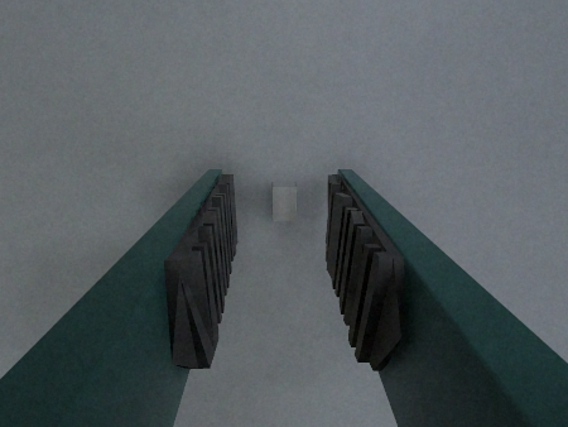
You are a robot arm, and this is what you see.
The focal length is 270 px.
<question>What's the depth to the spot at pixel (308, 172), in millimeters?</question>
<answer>~97 mm</answer>
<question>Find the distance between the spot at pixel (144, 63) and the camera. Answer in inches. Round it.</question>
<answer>~3 in</answer>
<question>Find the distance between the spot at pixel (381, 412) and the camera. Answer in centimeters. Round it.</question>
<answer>~17 cm</answer>
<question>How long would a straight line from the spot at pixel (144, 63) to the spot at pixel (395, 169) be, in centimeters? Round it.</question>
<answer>~9 cm</answer>
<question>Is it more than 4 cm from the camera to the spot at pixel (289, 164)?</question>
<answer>Yes</answer>
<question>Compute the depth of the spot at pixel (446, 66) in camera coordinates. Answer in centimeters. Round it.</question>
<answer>~8 cm</answer>
